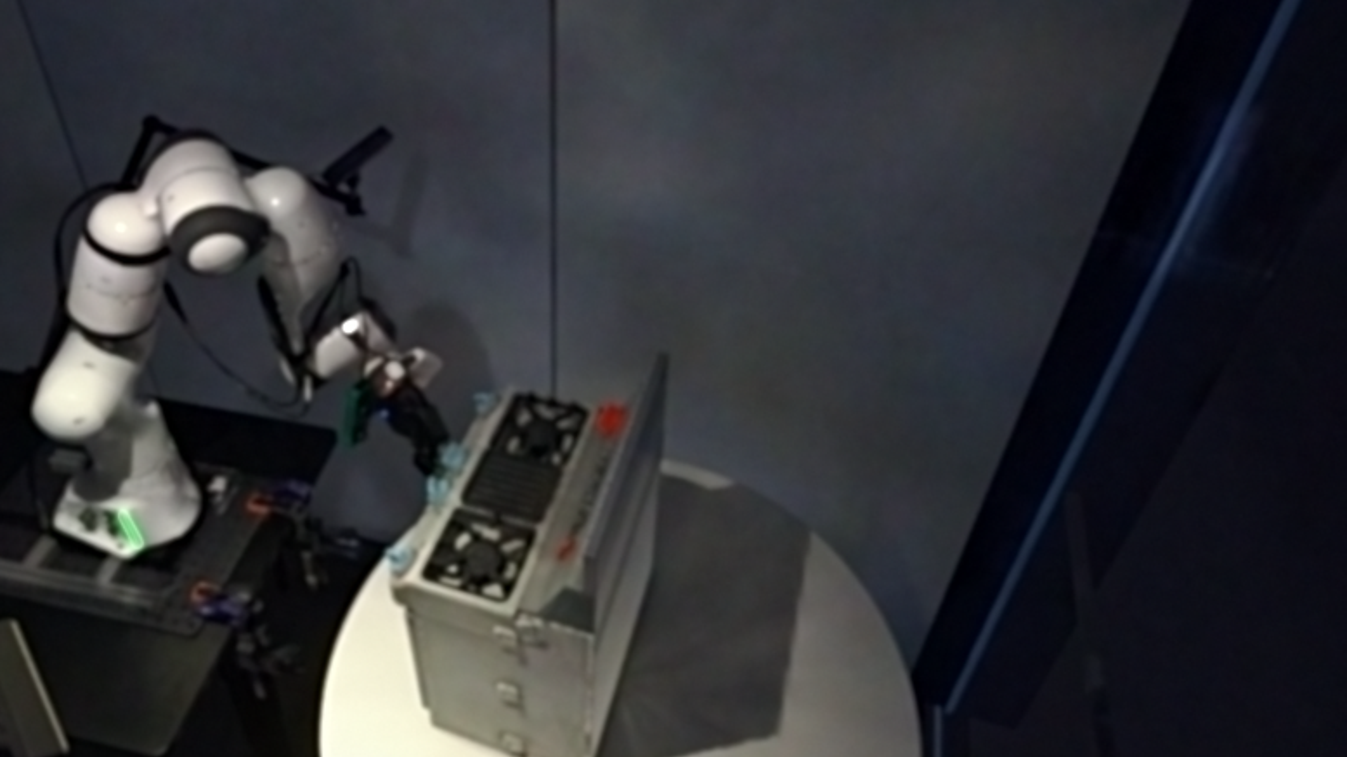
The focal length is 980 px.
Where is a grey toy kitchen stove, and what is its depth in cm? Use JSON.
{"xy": [538, 575], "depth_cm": 126.0}
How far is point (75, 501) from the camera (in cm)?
154.4
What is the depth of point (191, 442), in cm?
179.8
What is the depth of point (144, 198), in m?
1.25
